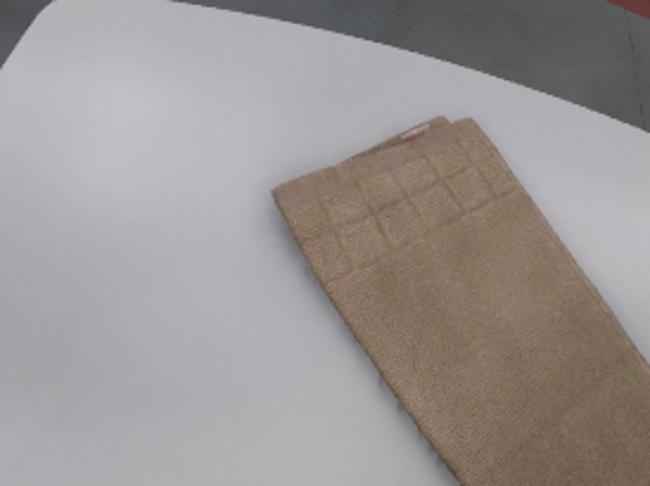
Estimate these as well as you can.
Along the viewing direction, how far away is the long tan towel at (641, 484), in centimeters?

30.3

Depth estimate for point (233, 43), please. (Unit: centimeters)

43.2

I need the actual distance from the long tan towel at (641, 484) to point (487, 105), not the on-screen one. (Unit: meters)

0.302

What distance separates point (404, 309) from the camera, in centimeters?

33.9

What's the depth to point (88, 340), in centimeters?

31.7

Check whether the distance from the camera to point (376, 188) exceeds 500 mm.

No.

